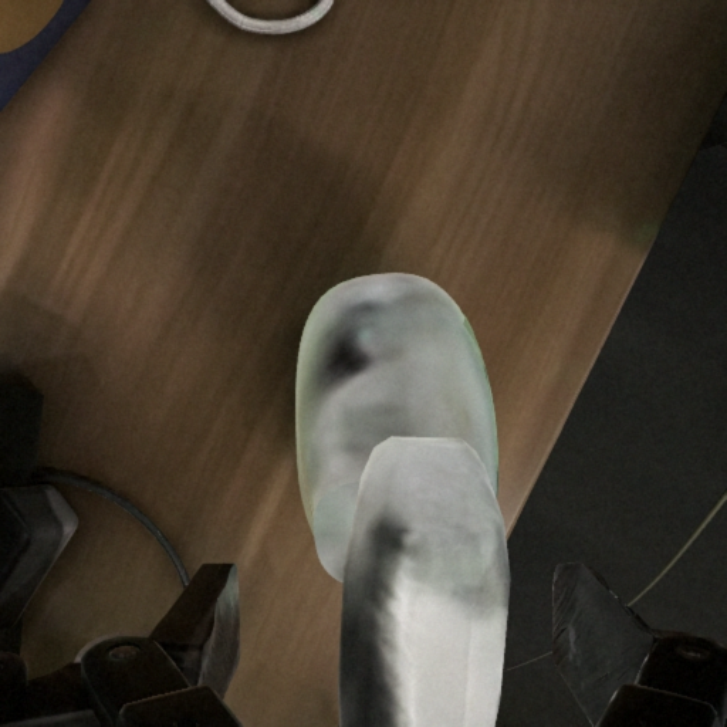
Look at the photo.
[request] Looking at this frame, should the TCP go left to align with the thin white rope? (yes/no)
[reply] yes
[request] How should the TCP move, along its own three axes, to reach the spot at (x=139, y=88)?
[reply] The hand-frame displacement from the fingertips to the spot at (x=139, y=88) is 4.6 in left, 6.2 in up and 9.0 in forward.
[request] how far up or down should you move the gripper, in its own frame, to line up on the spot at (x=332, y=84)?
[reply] The up/down move of the end effector in its own frame that lines it up with the spot at (x=332, y=84) is 6.3 in up.
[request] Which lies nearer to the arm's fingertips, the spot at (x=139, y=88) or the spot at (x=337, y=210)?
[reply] The nearer one: the spot at (x=337, y=210).
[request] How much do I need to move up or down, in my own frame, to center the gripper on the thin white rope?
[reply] Shift 7.5 in up to line up.
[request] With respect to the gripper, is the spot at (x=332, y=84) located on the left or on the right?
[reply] For the spot at (x=332, y=84), it's left.
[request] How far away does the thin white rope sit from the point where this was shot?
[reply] 14.3 in or so.
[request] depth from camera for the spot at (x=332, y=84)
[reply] The camera is 14.8 in from the spot at (x=332, y=84).
